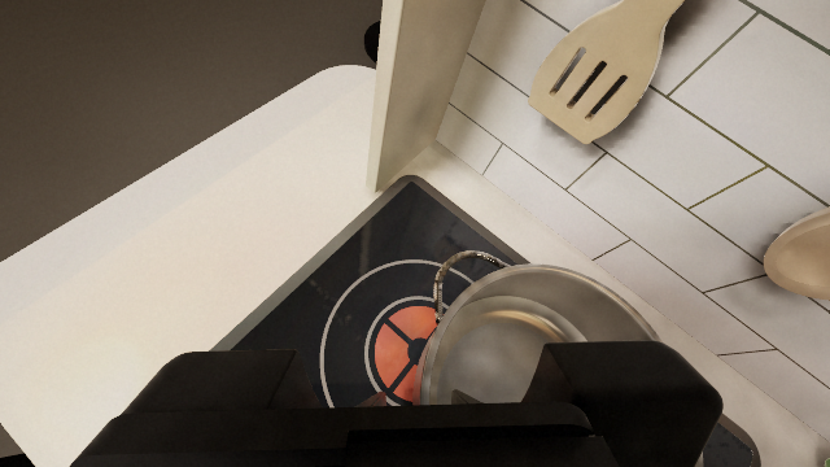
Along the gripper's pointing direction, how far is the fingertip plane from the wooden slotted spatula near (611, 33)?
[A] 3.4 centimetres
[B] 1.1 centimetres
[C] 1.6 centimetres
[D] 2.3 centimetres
[A] 3.4 centimetres

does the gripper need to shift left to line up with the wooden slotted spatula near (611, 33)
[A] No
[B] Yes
[A] No

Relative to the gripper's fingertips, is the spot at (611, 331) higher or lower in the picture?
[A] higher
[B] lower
[A] higher

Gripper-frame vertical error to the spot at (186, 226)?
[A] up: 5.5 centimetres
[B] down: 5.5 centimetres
[A] up: 5.5 centimetres

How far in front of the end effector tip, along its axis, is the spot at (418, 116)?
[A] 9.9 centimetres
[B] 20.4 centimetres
[A] 9.9 centimetres

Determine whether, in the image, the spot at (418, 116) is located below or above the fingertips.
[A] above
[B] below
[A] above

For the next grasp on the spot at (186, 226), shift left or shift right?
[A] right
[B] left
[B] left

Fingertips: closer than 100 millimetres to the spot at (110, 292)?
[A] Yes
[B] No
[B] No

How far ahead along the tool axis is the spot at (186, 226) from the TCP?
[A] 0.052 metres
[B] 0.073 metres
[B] 0.073 metres

